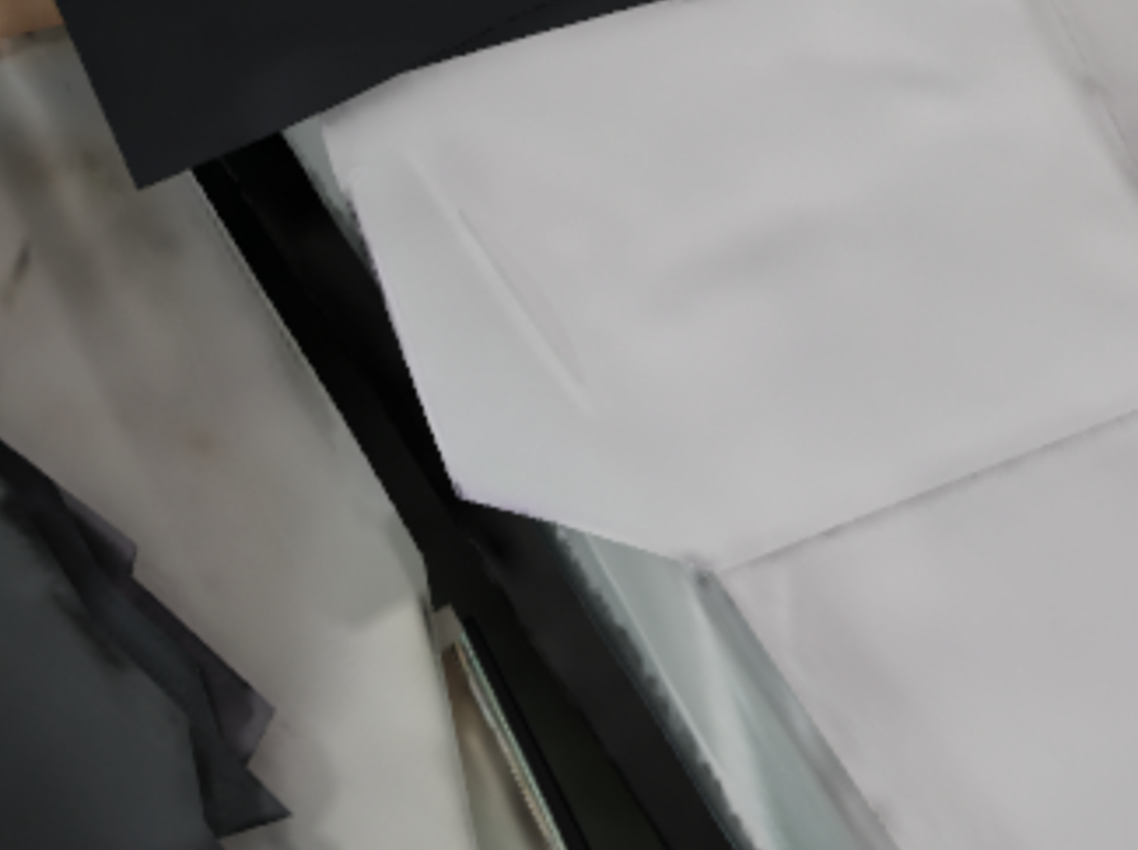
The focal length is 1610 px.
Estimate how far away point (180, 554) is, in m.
0.69
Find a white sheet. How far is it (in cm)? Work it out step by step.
Pixel: (905, 309)
Edges: (406, 364), (1063, 28)
Size in the image = √((1063 − 406)² + (364 − 28)²) = 738 px
Physical size ≈ 28.2 cm
Depth = focal length × physical size / size in the image = 1610 × 28.2 / 738 = 61.5 cm
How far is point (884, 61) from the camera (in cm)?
61.3
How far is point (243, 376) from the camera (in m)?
0.72
